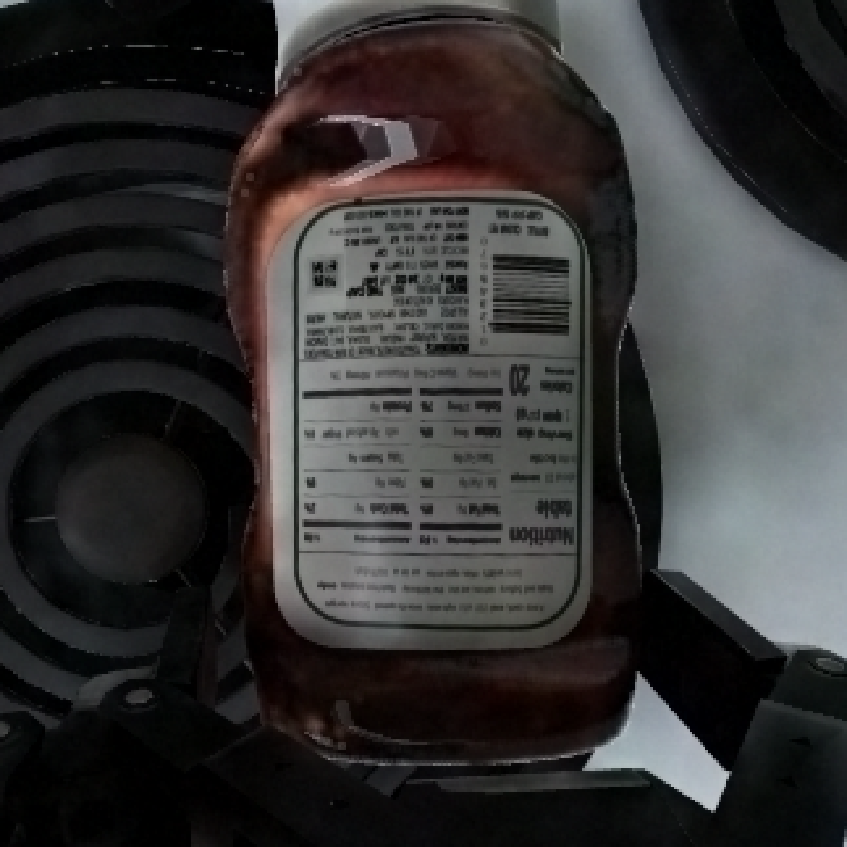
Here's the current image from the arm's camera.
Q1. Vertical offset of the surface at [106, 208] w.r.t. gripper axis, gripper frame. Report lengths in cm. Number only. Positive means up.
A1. 7.8

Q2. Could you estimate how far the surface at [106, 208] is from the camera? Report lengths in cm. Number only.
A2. 18.0

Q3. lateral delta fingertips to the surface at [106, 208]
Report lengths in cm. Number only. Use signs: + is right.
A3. -6.7

